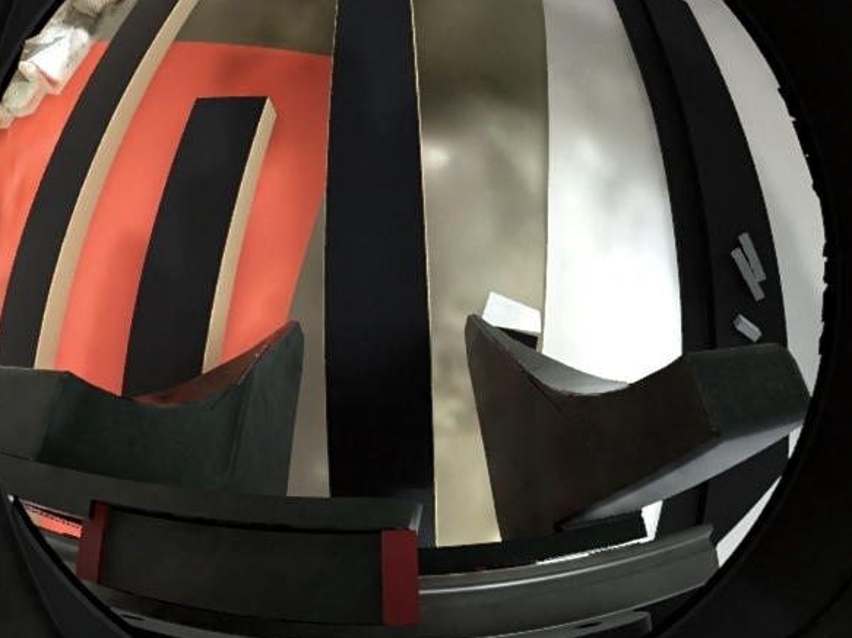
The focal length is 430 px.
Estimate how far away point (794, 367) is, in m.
0.036
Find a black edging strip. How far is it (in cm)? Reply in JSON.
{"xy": [699, 123], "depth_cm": 17.7}
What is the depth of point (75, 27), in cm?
18.8
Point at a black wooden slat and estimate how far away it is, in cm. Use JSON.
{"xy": [385, 409], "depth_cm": 15.1}
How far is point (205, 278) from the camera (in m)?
0.159
